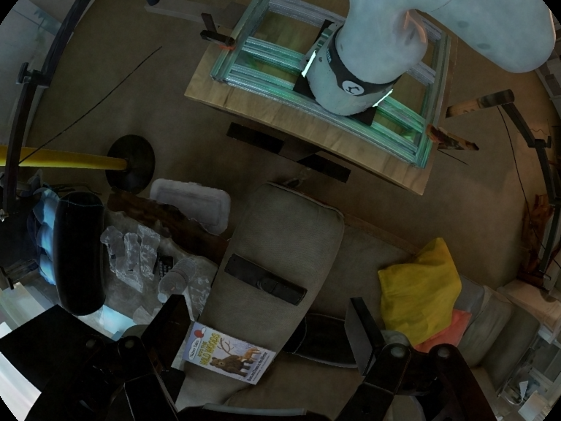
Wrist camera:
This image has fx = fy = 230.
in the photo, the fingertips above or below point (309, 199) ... Below.
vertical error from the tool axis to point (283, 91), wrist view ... 0.202 m up.
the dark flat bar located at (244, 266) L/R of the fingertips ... Left.
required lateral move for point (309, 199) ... Right.
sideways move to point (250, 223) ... 0.060 m to the left.
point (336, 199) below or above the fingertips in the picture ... Above.
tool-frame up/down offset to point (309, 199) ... 0.026 m down.
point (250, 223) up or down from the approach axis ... Down.
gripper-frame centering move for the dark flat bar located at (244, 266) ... 0.071 m to the left / 0.158 m down.
